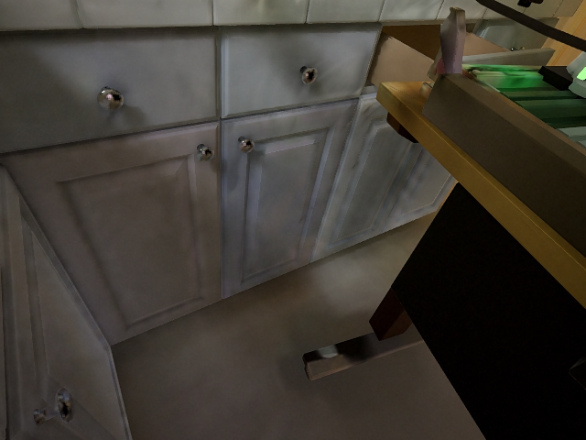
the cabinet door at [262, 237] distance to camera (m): 0.900
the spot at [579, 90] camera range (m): 0.395
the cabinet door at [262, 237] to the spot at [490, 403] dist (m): 0.597
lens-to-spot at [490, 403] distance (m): 0.490
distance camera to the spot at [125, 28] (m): 0.429
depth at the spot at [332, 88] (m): 0.666
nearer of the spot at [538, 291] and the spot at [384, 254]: spot at [538, 291]
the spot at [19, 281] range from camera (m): 0.366
